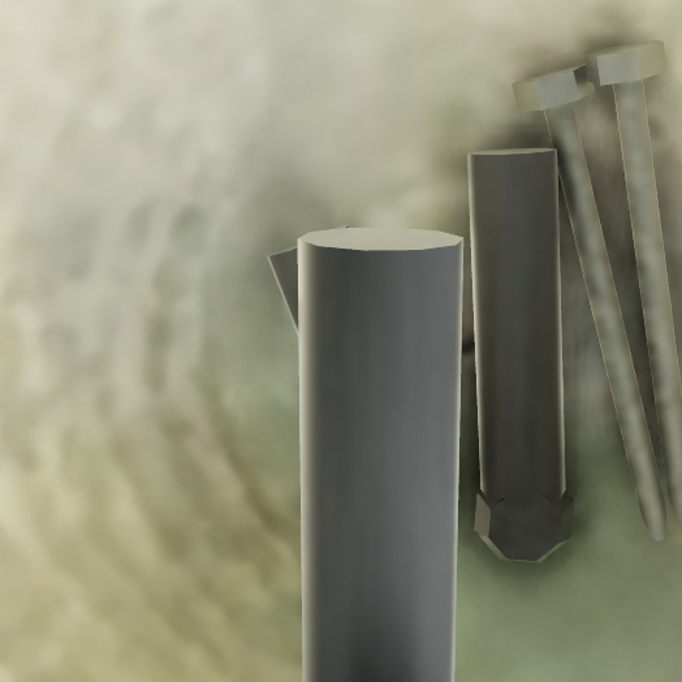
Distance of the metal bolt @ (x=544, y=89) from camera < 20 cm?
No.

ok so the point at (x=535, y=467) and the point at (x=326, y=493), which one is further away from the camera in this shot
point at (x=535, y=467)

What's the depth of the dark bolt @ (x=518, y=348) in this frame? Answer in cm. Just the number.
26.0

